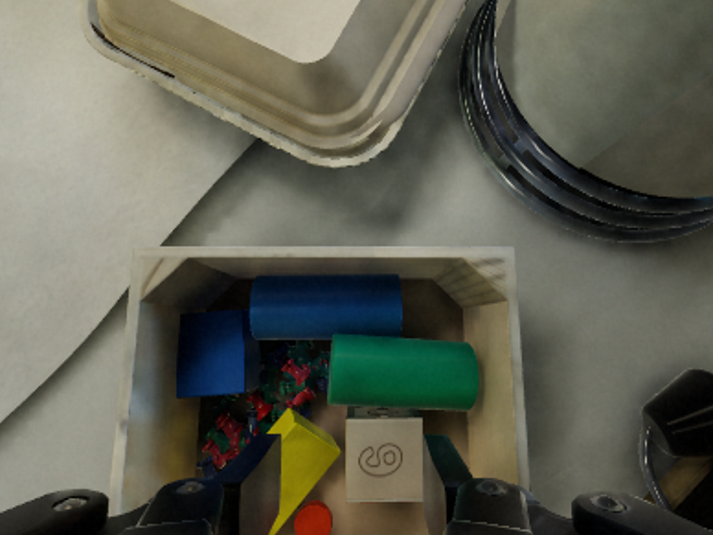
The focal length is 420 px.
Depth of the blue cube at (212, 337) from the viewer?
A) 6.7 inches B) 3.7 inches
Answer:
A
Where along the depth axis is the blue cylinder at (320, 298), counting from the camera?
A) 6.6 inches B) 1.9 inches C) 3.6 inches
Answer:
A
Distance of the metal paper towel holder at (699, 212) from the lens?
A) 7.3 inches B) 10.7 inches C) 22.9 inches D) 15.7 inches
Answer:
A
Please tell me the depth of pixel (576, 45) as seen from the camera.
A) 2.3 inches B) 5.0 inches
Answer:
B
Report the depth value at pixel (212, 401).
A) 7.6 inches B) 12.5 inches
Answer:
A
